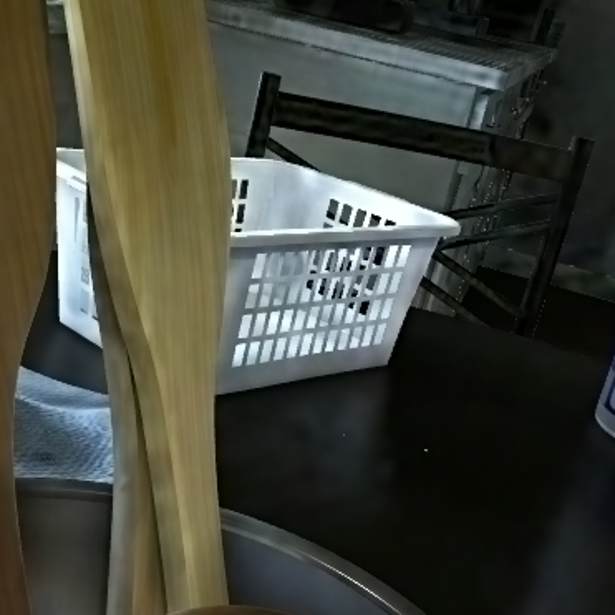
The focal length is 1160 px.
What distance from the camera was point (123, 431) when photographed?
0.749 ft

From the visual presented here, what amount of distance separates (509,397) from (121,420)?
68.0 cm

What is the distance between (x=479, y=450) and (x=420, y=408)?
64 millimetres

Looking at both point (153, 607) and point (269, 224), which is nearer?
point (153, 607)

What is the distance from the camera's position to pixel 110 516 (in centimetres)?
24.6

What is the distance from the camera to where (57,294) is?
863 mm

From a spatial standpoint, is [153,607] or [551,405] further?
[551,405]

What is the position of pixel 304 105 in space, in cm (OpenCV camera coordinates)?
(-0.5, -25.3, 146.5)

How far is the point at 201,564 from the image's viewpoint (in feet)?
0.751

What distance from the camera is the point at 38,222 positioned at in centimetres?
24.5

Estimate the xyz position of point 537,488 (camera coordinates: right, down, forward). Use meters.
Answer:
(0.142, 0.112, 0.722)

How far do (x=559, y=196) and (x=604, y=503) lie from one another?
874mm

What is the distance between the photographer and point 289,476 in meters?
0.652

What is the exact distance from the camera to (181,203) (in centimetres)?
23.8

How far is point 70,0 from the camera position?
0.215m

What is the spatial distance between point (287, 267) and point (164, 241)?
2.475ft
